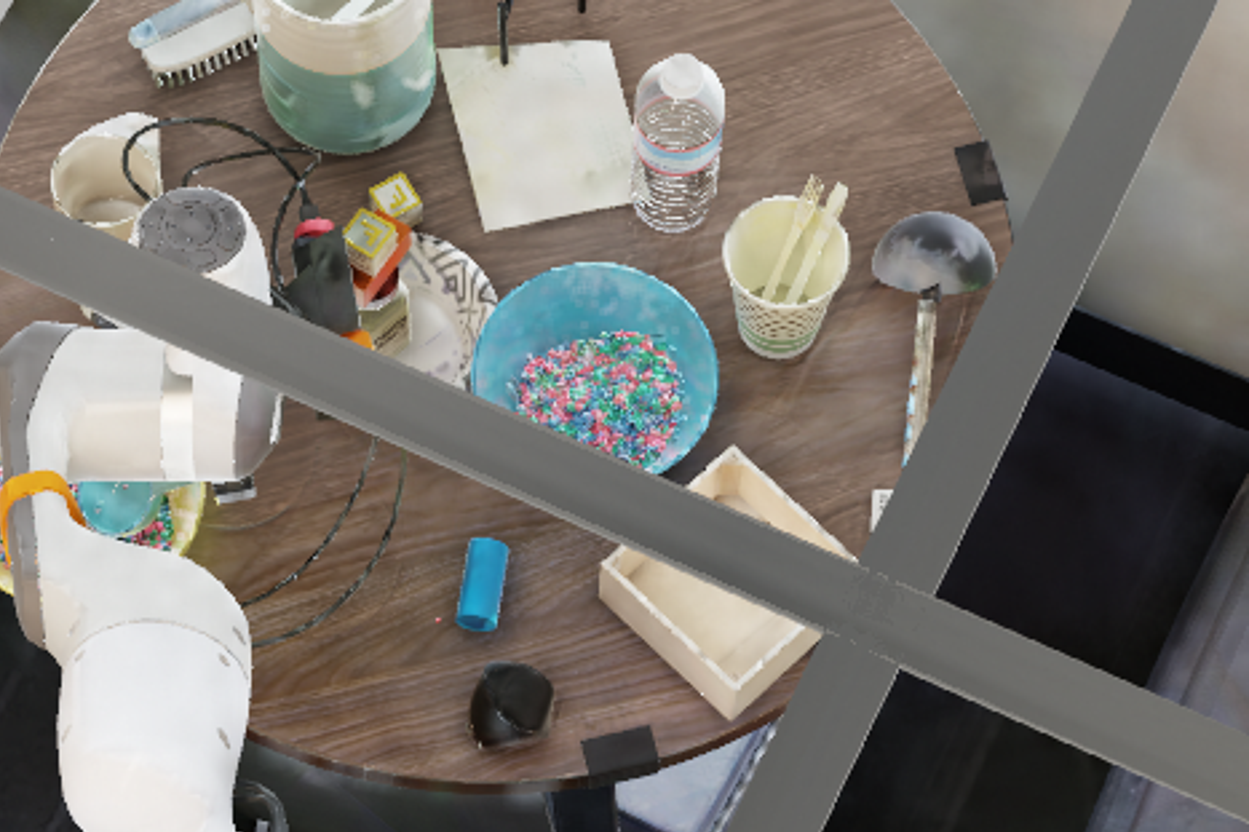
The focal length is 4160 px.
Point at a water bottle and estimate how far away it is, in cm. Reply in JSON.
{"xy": [669, 191], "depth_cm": 300.2}
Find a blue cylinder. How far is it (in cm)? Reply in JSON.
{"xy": [474, 595], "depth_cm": 293.0}
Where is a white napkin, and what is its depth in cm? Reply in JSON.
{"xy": [549, 145], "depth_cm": 308.0}
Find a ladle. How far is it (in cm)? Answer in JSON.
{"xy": [934, 236], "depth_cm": 298.5}
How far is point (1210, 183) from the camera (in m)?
3.727
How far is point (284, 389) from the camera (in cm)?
114.1
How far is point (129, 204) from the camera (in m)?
3.083
